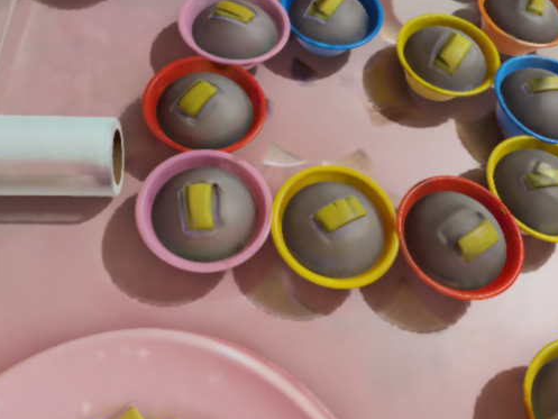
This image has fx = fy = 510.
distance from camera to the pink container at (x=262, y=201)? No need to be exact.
Around 0.30 m
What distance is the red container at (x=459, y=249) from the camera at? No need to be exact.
Around 0.29 m
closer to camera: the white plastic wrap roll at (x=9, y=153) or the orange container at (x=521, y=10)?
The white plastic wrap roll
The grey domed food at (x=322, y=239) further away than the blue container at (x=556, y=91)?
No
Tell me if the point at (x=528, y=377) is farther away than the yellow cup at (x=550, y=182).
No
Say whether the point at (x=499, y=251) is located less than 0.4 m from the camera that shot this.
Yes
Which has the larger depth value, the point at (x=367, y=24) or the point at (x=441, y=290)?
The point at (x=367, y=24)
